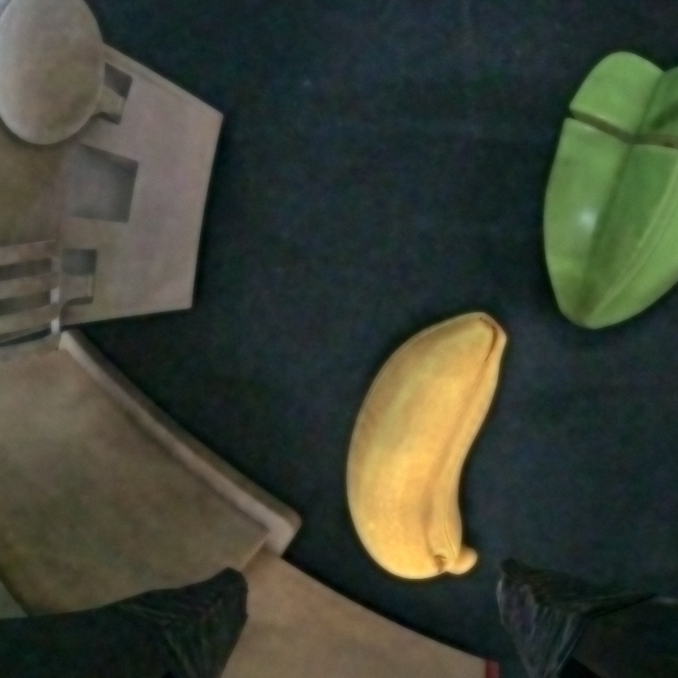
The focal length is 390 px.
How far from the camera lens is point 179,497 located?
12.9 centimetres

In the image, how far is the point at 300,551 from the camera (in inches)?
5.82

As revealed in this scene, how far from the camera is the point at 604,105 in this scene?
0.209 feet

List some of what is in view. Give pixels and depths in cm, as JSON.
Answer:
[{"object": "yellow toy banana", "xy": [399, 410], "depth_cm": 9.2}, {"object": "utensil", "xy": [78, 286], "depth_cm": 8.2}, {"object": "toy spoon", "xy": [52, 63], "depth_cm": 3.9}, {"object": "green toy vegetable", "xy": [604, 221], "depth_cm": 7.1}]

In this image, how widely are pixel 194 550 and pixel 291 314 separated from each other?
8.9cm

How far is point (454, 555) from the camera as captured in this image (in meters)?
0.109

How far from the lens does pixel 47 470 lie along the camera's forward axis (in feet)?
0.339

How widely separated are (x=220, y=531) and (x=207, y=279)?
0.306ft

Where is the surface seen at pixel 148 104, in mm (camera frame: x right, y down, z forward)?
(-56, -65, 87)

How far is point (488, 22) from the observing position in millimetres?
93

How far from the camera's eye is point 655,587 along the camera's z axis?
102 millimetres

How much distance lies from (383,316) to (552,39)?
0.373 ft

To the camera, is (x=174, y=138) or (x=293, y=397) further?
(x=293, y=397)

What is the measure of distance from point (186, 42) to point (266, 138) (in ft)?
0.250

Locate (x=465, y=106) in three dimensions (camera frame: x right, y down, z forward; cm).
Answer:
(3.9, -7.3, 10.2)

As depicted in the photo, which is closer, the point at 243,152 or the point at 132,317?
the point at 243,152

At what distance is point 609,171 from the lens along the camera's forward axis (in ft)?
0.218

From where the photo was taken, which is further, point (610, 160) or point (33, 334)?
point (33, 334)
